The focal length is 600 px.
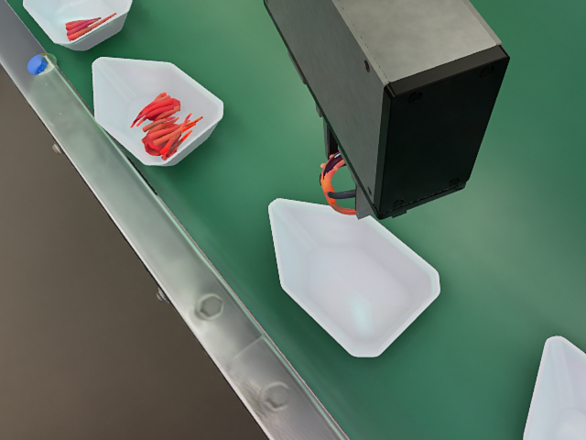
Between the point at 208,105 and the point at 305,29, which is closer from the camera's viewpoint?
the point at 305,29

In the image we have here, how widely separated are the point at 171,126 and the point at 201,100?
35 millimetres

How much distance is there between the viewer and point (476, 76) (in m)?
0.201

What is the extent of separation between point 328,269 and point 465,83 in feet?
0.833

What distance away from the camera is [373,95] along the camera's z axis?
0.211m

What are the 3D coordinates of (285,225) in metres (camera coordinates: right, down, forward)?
(-0.006, 0.004, 0.444)

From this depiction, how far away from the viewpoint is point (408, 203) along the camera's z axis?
262 millimetres

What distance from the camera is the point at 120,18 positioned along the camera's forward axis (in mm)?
560

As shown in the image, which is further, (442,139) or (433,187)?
(433,187)

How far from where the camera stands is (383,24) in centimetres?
20.9

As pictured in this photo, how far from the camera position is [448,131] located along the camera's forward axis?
8.80 inches

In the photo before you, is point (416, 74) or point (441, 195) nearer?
point (416, 74)

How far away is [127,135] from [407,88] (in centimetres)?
36.8

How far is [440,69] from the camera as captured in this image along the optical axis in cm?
19.8

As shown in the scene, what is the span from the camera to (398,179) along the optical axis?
0.787ft

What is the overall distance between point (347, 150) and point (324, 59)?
4.3cm

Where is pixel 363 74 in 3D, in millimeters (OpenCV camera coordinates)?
(25, -51, 212)
